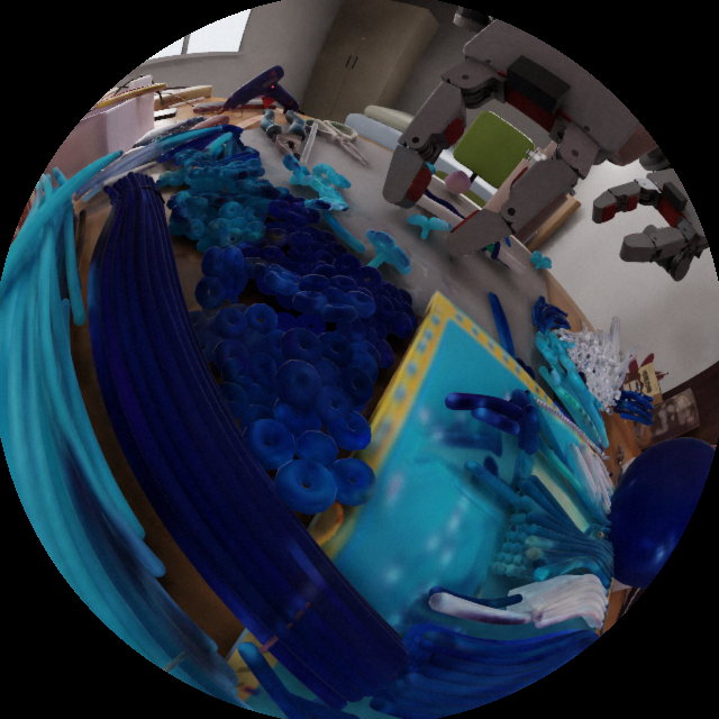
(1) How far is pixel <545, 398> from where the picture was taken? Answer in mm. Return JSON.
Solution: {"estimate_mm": 144}
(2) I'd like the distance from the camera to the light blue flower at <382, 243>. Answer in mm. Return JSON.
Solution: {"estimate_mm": 131}
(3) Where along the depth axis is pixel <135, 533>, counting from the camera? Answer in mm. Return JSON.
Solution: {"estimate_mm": 40}
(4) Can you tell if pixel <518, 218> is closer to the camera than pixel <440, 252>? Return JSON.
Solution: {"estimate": true}
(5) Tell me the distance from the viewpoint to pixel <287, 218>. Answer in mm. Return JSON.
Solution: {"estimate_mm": 128}
